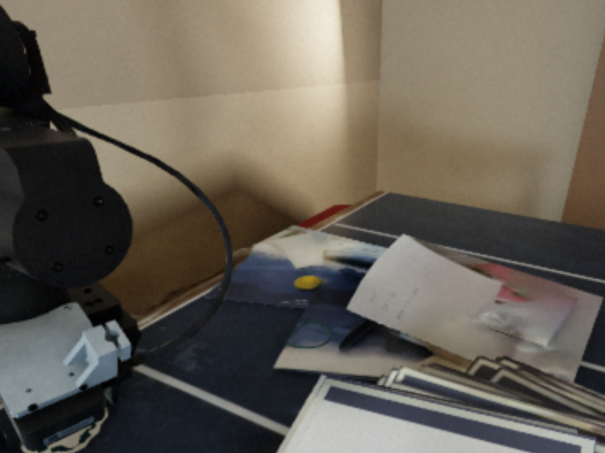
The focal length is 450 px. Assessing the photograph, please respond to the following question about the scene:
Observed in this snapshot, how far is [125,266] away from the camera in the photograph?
1522mm

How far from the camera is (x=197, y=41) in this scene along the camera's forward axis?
1624mm

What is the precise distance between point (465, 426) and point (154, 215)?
1483 mm

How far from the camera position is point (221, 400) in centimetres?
38.6

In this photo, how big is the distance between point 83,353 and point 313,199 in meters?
2.069

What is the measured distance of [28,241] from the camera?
23.2 centimetres

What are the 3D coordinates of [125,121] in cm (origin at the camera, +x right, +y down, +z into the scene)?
(-48.3, -28.3, 146.0)

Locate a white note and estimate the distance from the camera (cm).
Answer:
(428, 302), 43.1 cm

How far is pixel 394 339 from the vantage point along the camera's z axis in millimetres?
445

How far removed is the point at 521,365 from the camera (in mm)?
252

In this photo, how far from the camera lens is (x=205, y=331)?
49.0 centimetres

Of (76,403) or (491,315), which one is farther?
(491,315)

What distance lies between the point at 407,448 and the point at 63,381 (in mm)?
195

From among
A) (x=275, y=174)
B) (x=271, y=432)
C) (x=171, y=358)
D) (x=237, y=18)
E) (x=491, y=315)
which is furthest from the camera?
(x=275, y=174)

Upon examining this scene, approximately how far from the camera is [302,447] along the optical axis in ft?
0.751

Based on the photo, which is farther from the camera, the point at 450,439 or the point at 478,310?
the point at 478,310

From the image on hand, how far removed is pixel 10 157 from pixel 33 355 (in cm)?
12.1

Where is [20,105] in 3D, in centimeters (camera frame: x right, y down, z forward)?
(-16.0, -6.7, 31.3)
